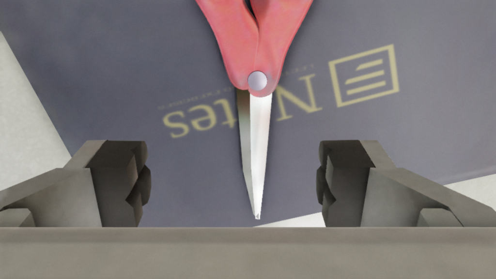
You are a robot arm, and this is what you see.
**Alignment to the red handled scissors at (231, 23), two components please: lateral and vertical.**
Left by 4 millimeters, up by 23 millimeters.

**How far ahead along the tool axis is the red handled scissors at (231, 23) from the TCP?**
93 millimeters.

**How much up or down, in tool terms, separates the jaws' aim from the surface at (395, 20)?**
Up by 23 millimeters.

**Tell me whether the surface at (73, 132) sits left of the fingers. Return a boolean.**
True

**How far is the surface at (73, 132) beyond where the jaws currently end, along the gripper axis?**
101 millimeters.

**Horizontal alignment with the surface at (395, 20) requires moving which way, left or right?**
Right.

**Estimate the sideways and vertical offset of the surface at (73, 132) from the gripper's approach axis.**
Left by 95 millimeters, down by 38 millimeters.

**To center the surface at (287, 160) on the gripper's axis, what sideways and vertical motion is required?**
Right by 27 millimeters, down by 55 millimeters.

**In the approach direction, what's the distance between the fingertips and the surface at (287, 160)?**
100 millimeters.

